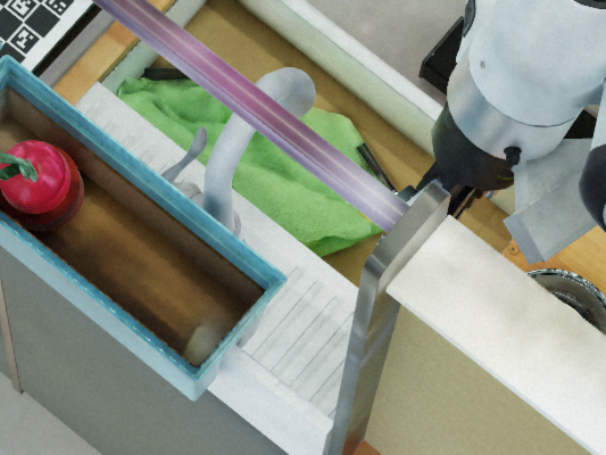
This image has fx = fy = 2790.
Q: The grey tap @ 189,189 closer than the surface at 368,266? Write 1 for yes and 0 for no.
A: 0
Q: Find the real distance, not the image one, between the surface at 76,65 and the red radish @ 38,188. A rough figure will do. Reply in plain English.
A: It comes to 0.2 m.
Q: What distance separates the teal planter box @ 121,232 from the camera? A rough figure will do. Reply in plain English.
A: It's roughly 2.0 m from the lens.
Q: How far away from the viewer does the surface at 76,65 sit? A rough figure will do. Reply in plain English.
A: It's about 2.2 m away.
Q: What's the depth of the surface at 165,266 in this frame? A rough figure will do. Reply in plain English.
A: Estimated at 2.0 m.
Q: Does the red radish @ 38,188 lie farther from the camera than the surface at 119,388? Write 1 for yes and 0 for no.
A: 0
